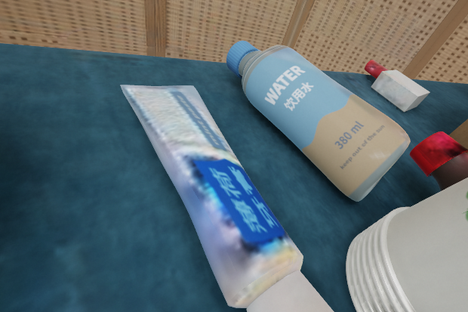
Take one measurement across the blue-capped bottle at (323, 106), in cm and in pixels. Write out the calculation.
Physical size ≈ 5.4 cm
Edge pixels: (291, 140), (343, 86)
Size in pixels = √((343 − 291)² + (140 − 86)²) = 75 px
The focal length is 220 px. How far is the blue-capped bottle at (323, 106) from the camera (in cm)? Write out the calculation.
Distance = focal length × physical size / size in pixels = 220 × 5.4 / 75 = 15.8 cm
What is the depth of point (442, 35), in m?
0.820
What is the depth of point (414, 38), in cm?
84.7
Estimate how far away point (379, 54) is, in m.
0.901
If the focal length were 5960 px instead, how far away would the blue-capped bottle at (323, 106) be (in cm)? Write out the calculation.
Distance = focal length × physical size / size in pixels = 5960 × 5.4 / 75 = 429.1 cm
